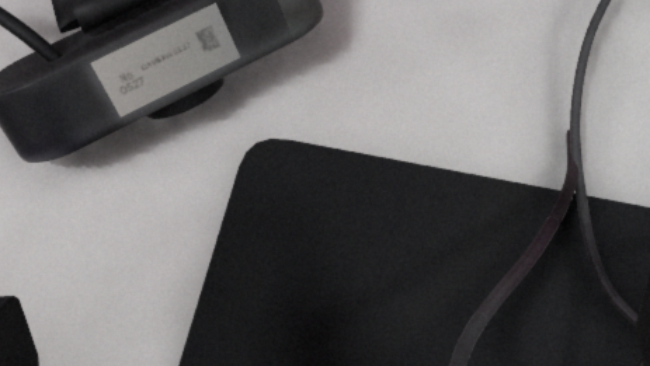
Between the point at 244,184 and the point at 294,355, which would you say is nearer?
the point at 294,355

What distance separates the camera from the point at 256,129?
22.2 cm

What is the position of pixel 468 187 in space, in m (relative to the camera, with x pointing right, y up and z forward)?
(0.038, -0.001, 0.210)

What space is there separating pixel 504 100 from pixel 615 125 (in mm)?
32

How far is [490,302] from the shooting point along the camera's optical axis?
0.553 ft

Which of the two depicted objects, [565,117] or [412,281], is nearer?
[412,281]

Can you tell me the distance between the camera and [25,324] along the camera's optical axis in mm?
113

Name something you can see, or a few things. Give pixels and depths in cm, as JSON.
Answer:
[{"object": "black cable", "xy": [28, 32], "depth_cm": 19.6}]

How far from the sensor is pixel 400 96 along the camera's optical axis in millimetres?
226

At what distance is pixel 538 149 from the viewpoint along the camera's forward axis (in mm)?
218

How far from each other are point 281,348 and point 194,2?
88 mm

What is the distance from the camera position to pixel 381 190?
0.689ft

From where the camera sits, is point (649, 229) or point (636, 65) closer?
point (649, 229)

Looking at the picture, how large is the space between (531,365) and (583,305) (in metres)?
0.02

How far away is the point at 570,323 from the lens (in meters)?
0.19

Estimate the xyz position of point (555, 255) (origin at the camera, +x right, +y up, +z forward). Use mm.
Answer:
(59, -19, 201)

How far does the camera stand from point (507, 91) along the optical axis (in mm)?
226

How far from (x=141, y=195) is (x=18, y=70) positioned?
4.4cm
